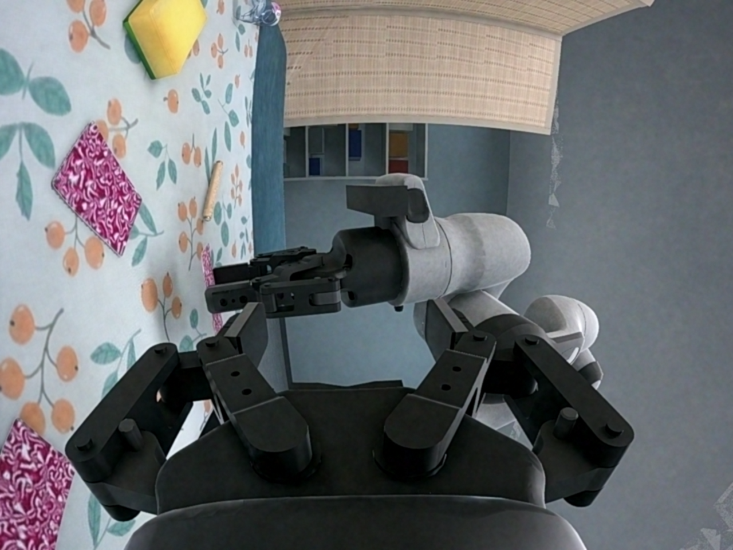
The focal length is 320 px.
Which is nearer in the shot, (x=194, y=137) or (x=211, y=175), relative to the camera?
(x=194, y=137)

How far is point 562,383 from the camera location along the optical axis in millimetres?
76

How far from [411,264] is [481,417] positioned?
43.7cm

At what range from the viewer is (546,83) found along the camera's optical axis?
3.203 ft

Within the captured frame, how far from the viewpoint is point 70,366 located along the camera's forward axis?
13.4cm

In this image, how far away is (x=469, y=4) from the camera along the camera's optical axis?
759 millimetres

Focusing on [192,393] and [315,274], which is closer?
[192,393]

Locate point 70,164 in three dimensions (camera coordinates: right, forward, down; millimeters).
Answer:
(-180, 130, -67)

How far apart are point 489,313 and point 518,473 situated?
0.908 ft

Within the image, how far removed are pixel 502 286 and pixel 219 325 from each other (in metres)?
0.319

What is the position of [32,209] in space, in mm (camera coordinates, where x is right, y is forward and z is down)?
(-180, 106, -35)

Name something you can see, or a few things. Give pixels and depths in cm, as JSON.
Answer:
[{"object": "light brown wooden stick", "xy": [215, 175], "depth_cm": 36.6}, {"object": "yellow sponge", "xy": [168, 42], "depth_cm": 17.6}, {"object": "card", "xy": [107, 213], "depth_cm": 17.6}]

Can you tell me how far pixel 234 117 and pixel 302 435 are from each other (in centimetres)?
50.7

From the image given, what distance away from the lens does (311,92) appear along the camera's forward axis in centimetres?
100.1

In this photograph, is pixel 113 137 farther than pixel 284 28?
No

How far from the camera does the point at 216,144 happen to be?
378 mm

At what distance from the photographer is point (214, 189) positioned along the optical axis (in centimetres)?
36.1

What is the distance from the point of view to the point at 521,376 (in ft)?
0.325
